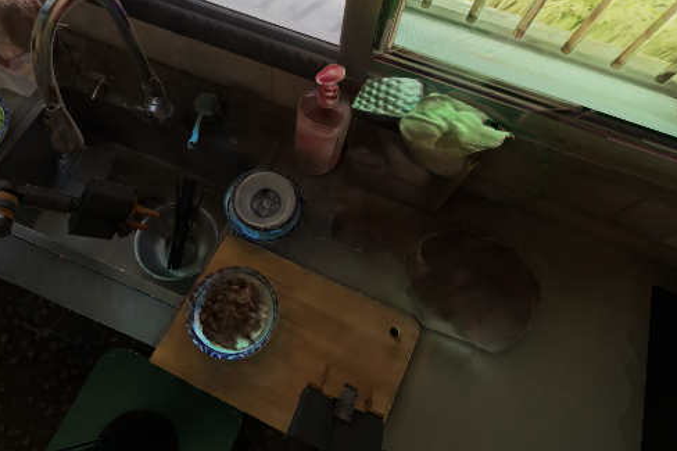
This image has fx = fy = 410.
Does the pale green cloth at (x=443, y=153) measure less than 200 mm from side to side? yes
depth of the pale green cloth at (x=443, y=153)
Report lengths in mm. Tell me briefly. The camera is 728 mm from the pale green cloth at (x=443, y=153).
